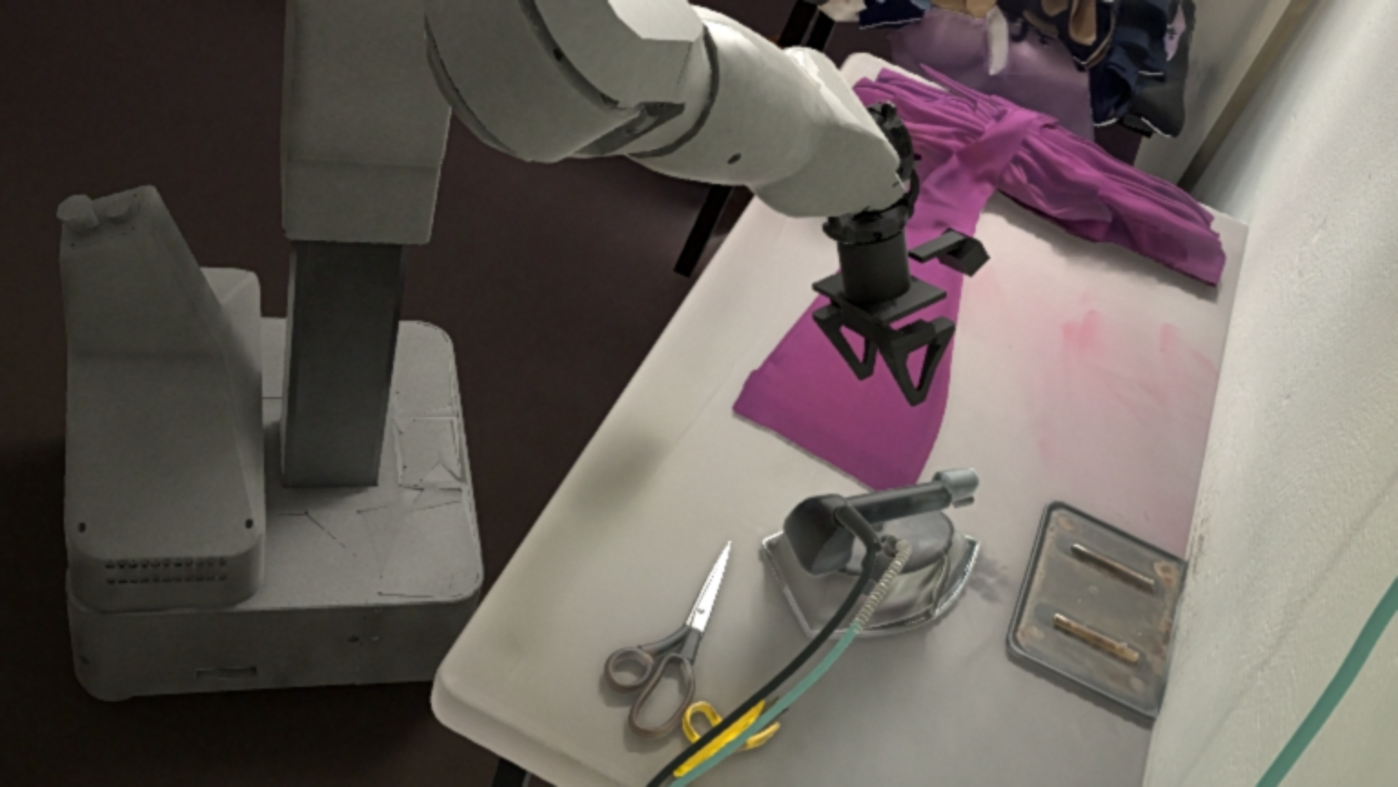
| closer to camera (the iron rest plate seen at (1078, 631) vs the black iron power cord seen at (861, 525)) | the black iron power cord |
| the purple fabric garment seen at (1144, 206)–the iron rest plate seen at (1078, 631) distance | 0.65 m |
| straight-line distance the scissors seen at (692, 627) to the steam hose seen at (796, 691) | 0.16 m |
